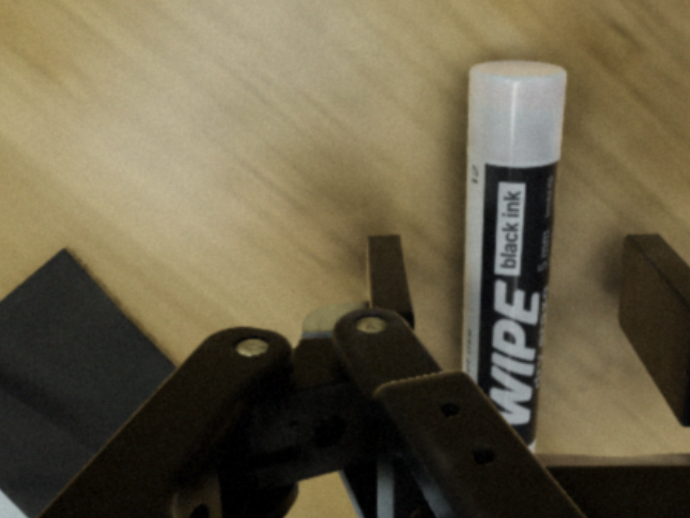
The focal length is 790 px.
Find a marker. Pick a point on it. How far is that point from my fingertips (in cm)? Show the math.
Where the fingertips would meet: pixel (509, 271), depth ≈ 17.1 cm
Marker: pixel (522, 210), depth ≈ 15.2 cm
Forward = object depth - fingertip depth = 15.2 - 17.1 = -1.9 cm
Right of the fingertips ≈ -0.1 cm
Down from the fingertips ≈ -1.5 cm
Total distance = √(forward² + right² + down²) = √((-1.9)² + (-0.1)² + (-1.5)²) = 2.4 cm
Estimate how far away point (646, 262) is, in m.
0.152
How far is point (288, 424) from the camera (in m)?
0.118
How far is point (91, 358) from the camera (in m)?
0.182
